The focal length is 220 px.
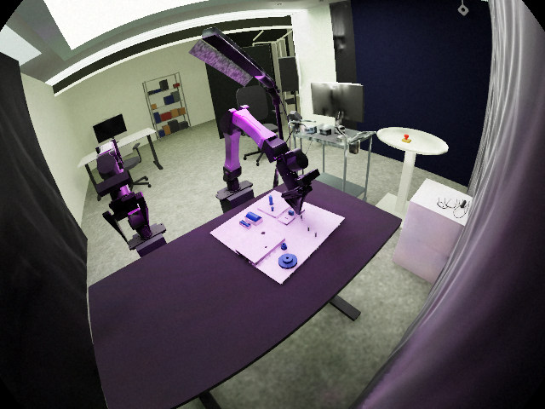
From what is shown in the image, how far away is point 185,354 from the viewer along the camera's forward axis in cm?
46.4

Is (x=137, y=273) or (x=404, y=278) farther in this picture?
(x=404, y=278)

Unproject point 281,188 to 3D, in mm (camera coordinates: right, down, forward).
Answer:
(44, -78, 1096)

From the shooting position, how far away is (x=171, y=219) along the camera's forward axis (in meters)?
2.330

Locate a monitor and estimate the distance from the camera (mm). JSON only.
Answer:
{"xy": [325, 101], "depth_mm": 1795}

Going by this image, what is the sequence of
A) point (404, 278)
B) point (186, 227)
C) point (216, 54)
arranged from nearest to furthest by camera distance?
point (216, 54) → point (404, 278) → point (186, 227)

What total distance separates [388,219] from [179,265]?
0.825 m

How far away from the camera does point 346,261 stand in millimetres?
677

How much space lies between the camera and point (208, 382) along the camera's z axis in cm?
40.1

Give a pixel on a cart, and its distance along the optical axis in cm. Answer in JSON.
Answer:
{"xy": [328, 178], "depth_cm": 228.9}

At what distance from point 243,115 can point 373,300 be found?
1341 millimetres

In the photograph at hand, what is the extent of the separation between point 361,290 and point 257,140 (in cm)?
120.7

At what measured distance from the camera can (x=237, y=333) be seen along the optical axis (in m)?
0.515

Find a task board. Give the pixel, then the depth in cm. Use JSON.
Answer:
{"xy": [267, 228], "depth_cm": 82.8}

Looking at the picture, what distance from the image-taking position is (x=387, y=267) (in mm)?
1478

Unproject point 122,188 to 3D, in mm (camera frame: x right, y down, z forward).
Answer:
(-412, -43, 513)

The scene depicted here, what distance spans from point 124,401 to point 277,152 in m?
0.905

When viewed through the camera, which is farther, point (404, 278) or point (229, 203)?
point (404, 278)

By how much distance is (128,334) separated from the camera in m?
0.501

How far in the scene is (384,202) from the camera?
6.909 feet

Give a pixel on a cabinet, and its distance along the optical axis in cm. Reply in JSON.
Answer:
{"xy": [430, 250], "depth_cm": 118.5}
